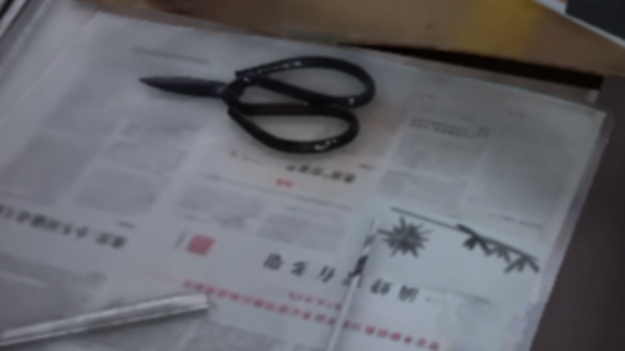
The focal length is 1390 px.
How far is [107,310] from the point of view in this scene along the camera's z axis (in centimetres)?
78.4

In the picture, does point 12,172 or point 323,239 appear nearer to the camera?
point 323,239

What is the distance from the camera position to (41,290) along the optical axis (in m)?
0.82

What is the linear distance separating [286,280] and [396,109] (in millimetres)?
152

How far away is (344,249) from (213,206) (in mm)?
90

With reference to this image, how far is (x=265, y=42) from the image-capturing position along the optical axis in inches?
37.53

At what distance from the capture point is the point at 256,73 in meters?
0.92

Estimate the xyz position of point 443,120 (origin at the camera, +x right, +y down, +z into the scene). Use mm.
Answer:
(83, -35, 881)

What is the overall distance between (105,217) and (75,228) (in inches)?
0.75

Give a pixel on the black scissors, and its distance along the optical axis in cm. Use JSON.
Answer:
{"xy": [316, 103], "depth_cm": 89.7}

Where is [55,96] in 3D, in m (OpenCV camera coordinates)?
(-0.172, -0.053, 0.939)

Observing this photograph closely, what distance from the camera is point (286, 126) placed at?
0.90 meters

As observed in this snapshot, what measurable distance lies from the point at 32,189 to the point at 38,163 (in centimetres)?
2.3

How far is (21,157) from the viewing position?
0.90m

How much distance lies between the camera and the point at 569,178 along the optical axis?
83.9cm

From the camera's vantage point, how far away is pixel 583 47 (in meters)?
0.89

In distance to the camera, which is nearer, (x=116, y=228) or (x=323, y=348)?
(x=323, y=348)

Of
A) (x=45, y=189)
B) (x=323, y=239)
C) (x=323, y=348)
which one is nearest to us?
(x=323, y=348)
